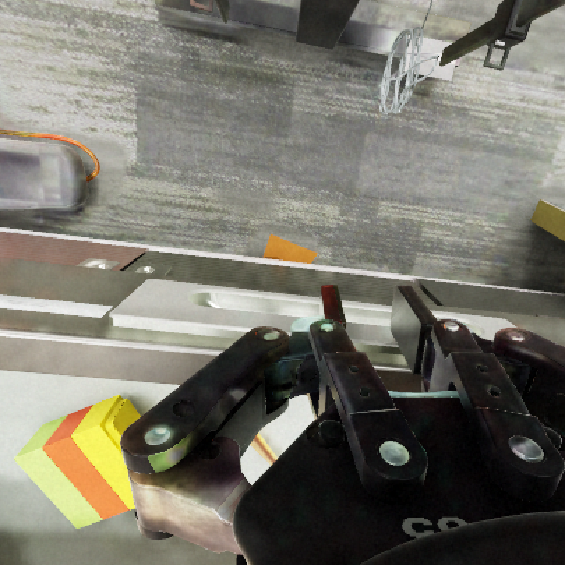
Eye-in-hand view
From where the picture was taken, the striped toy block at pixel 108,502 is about 24.2 cm away.
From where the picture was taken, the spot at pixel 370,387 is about 8.8 cm away.
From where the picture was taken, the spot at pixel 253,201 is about 99.7 cm away.
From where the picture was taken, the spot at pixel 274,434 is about 26.6 cm away.
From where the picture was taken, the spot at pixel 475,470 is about 7.3 cm away.
